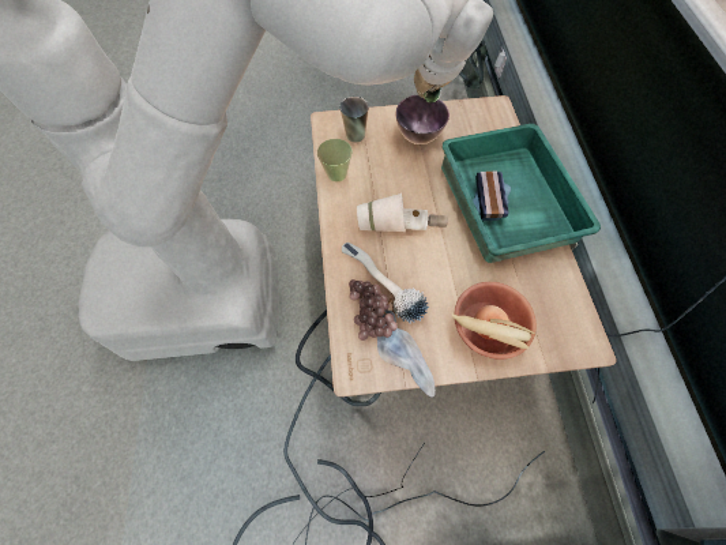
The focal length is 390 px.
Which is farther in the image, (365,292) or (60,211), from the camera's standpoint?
(60,211)

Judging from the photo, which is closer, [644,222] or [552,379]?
[644,222]

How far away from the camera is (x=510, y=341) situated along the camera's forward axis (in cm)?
75.3

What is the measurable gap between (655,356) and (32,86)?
1184 mm

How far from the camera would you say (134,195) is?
0.52 m

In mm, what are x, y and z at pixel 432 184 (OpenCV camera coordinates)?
(183, -230, 1010)

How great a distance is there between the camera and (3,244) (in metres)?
1.48

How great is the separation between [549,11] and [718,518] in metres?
1.38

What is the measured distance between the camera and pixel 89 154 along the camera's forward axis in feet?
1.90

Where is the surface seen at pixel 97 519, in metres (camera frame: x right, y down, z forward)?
(-0.748, 0.698, 1.096)

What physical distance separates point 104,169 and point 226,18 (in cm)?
31.4

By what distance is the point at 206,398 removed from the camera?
122.9cm

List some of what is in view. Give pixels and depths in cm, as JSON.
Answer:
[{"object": "green tray", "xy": [537, 191], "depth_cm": 99.1}, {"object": "peeled banana", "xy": [477, 326], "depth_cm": 75.8}, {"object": "dark cup", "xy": [352, 126], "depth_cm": 101.0}, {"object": "dark purple bowl", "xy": [425, 121], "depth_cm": 108.7}, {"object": "dark purple grapes", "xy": [372, 311], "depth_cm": 82.6}, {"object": "crumpled cloth", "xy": [413, 360], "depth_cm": 80.3}]

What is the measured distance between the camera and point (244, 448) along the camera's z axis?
1.17 metres

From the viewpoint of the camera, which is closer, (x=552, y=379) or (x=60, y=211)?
(x=552, y=379)

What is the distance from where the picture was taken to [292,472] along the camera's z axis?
3.683ft

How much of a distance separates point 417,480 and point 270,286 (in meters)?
0.73

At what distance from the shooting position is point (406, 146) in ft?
3.50
